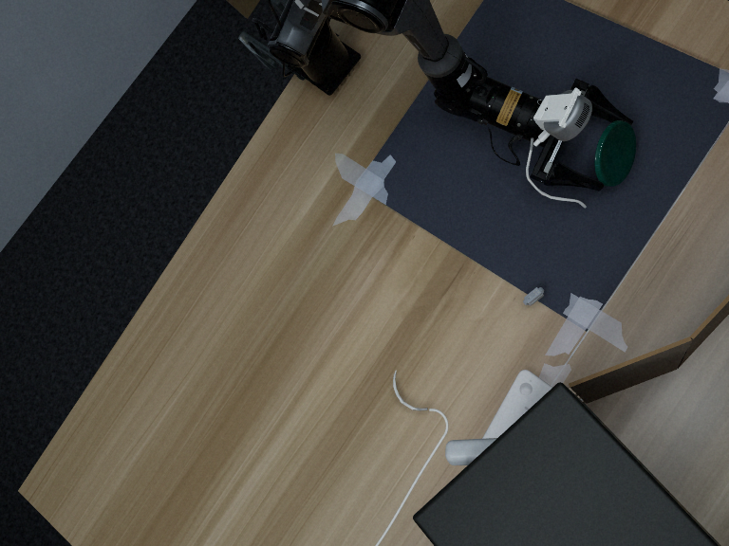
### Along the viewing direction, how far away is the green round disc at pixel <613, 154>? Use meters. Leave out the unit.
1.09

### Along the viewing direction, how far away is the point at <278, 292>? Use meters. Leave out the unit.
1.26

### Along the viewing direction, how far away is the point at <336, 318>? Use meters. Leave out the unit.
1.22

